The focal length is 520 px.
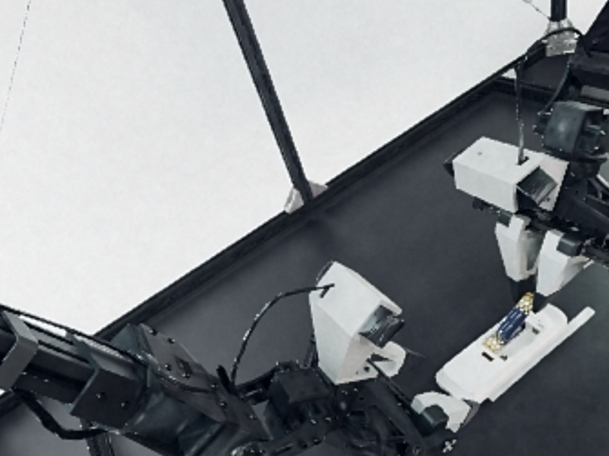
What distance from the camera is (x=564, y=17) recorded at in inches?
37.48

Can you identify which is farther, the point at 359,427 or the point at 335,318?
the point at 359,427

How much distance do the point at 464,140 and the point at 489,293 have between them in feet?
1.076

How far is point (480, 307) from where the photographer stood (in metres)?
0.588

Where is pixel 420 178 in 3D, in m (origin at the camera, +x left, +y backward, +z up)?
(-0.176, -0.803, 0.074)

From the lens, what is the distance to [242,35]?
2.126 feet

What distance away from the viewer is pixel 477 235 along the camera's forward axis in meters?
0.677

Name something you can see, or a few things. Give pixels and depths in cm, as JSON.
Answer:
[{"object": "white strip", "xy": [575, 326], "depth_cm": 53.6}, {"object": "white remote controller", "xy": [462, 373], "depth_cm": 51.0}]

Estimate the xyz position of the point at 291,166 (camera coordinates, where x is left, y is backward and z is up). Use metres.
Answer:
(0.019, -0.765, 0.089)

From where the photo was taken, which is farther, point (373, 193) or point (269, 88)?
point (373, 193)

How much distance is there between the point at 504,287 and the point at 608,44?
28.6 cm

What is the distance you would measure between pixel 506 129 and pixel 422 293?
35.5cm

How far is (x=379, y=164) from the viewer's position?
2.807 feet

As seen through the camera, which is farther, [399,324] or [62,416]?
[62,416]

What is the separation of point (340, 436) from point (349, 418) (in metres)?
0.020

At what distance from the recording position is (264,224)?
0.797 metres

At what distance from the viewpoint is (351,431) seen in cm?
40.9

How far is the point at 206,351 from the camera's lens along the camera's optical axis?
2.165 ft
